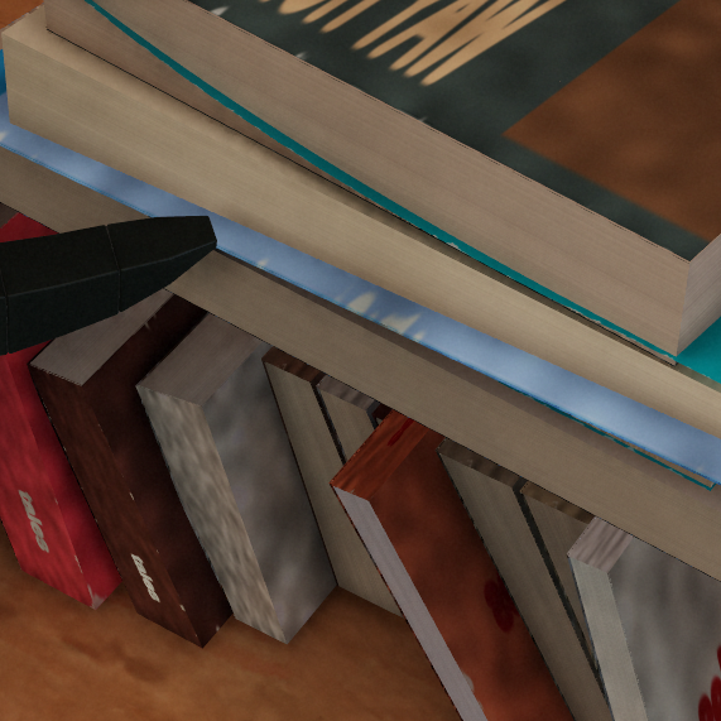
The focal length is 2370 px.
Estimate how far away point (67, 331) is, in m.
0.493
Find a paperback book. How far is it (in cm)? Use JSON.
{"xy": [417, 269], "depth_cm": 52.5}
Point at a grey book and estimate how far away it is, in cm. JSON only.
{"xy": [231, 486], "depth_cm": 88.5}
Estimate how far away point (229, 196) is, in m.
0.545
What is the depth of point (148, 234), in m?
0.496
